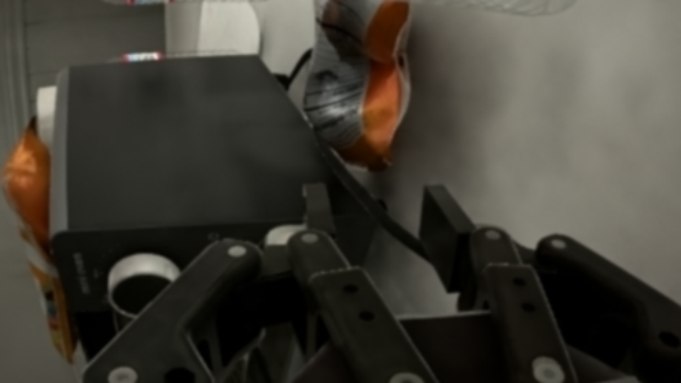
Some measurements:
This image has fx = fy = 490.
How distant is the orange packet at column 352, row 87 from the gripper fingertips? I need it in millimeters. That's about 100 mm.
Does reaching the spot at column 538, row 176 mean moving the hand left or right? For the spot at column 538, row 176, it's right.
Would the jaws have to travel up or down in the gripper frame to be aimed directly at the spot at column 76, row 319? You'd move down.
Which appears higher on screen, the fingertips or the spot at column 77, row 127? The spot at column 77, row 127 is higher in the camera image.
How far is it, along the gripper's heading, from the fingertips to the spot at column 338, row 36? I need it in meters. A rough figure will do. Around 0.11 m to go.
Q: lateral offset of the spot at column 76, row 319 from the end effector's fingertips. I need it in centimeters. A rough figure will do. Estimate: 17 cm to the left.
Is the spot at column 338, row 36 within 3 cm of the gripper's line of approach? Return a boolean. false
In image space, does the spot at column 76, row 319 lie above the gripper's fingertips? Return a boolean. False.
